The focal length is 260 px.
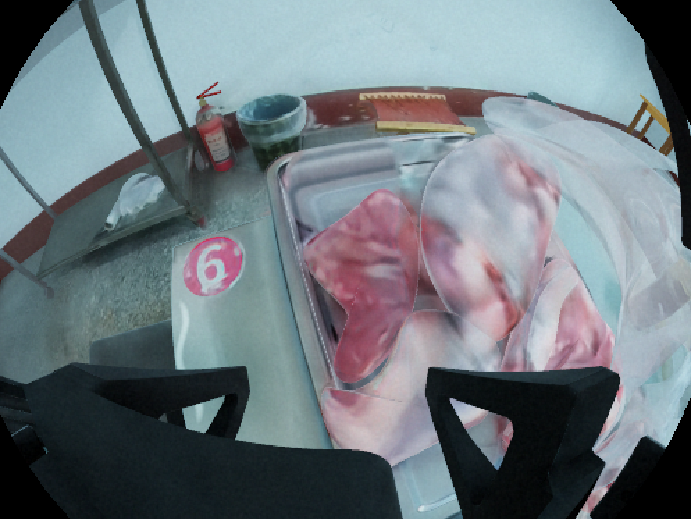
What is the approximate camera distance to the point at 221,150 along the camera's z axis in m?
0.885

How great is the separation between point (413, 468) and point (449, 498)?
5.1 cm

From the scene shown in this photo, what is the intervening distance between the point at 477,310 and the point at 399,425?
0.331 ft

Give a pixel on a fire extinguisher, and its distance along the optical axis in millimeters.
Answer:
[223, 162], 928 millimeters

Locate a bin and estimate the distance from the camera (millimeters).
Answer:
[267,121], 717 millimeters

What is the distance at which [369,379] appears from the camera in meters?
0.198

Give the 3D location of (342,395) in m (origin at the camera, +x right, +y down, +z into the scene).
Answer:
(-0.002, 0.088, 0.151)

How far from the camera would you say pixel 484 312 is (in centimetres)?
17.4

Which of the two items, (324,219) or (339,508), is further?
(324,219)

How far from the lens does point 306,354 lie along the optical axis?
0.174m

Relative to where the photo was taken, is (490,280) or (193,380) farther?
(490,280)

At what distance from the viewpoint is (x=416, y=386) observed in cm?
15.4

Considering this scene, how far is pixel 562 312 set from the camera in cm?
17.2

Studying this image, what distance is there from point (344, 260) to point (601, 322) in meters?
0.275

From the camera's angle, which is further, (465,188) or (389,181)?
(389,181)

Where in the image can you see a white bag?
[141, 191]

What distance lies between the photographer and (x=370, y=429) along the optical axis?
0.139 m

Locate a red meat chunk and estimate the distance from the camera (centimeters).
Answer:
(363,245), 20.8 centimeters

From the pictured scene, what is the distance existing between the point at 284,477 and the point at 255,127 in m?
0.900

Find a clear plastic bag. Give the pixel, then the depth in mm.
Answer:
(608,159), 68 mm

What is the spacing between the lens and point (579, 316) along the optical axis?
0.170 metres

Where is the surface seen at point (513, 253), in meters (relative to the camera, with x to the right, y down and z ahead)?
(0.142, -0.005, 0.186)
